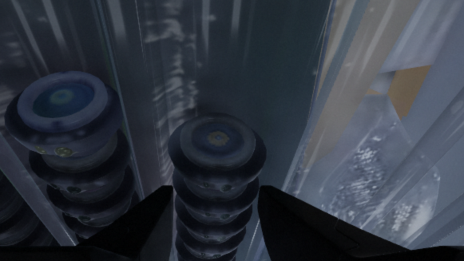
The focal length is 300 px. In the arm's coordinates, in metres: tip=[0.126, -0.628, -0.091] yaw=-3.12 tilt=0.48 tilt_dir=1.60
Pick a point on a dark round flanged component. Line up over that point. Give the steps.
Dark round flanged component: pixel (193, 145)
Going straight down, the gripper lands at: (214, 183)
Gap right in the image ~ -0.008 m
Gap up in the image ~ 0.009 m
Image right, in the arm's axes = (cos(yaw), sin(yaw)) = (cos(-3.12), sin(-3.12)) = (-1.000, -0.022)
Image up, in the arm's axes = (-sin(yaw), cos(yaw)) = (0.022, -1.000)
Move = gap right * image right + gap up * image up = -0.008 * (-1.000, -0.022) + 0.009 * (0.022, -1.000) = (0.008, -0.009) m
Target = tip + move = (0.126, -0.628) + (0.008, -0.009) = (0.134, -0.637) m
Distance to move = sqrt(0.008**2 + (-0.009)**2) = 0.012 m
Lined up before the move (within 0.02 m)? 0.012 < 0.02, so yes
